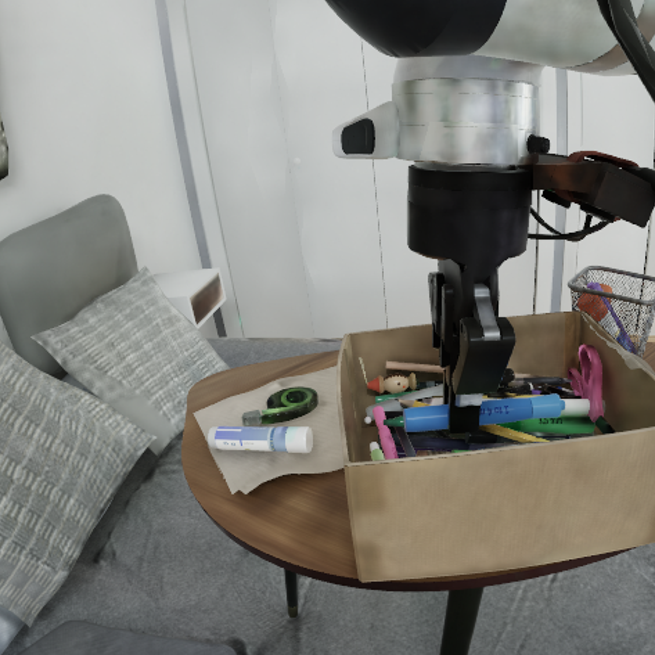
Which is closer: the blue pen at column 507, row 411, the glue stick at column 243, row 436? The blue pen
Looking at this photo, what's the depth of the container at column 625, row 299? 477 millimeters
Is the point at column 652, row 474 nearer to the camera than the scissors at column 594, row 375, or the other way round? The point at column 652, row 474
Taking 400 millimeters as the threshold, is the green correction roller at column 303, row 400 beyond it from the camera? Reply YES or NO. YES
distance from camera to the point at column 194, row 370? 1386 millimeters
